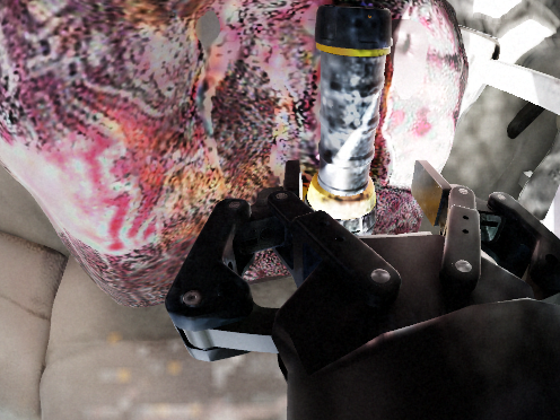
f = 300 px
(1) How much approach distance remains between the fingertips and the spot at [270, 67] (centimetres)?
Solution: Approx. 6.1 cm.
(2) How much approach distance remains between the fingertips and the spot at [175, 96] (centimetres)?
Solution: Approx. 2.5 cm.
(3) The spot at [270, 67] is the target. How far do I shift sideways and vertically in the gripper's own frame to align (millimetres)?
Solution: Left 52 mm, then up 53 mm.
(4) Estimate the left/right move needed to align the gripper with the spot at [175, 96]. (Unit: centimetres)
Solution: Left 11.1 cm.
